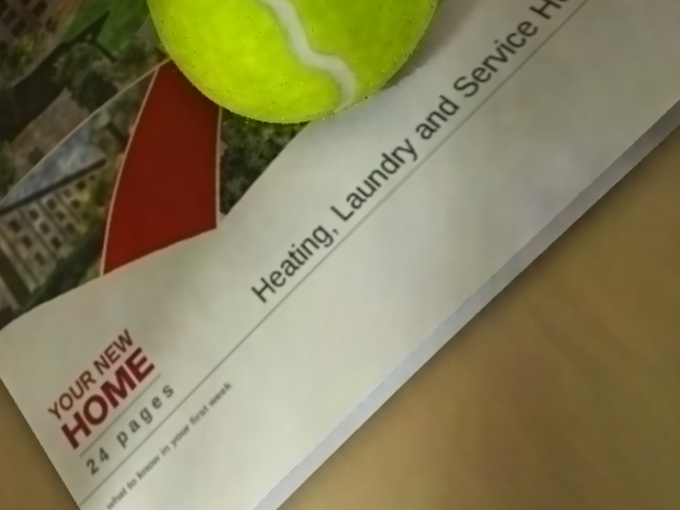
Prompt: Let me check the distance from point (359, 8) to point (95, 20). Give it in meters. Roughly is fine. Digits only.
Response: 0.12

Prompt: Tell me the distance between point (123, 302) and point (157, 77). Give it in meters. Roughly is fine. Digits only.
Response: 0.07

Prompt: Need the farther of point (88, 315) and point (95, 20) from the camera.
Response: point (95, 20)

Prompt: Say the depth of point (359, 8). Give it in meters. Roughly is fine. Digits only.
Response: 0.09

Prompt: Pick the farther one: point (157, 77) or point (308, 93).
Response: point (157, 77)

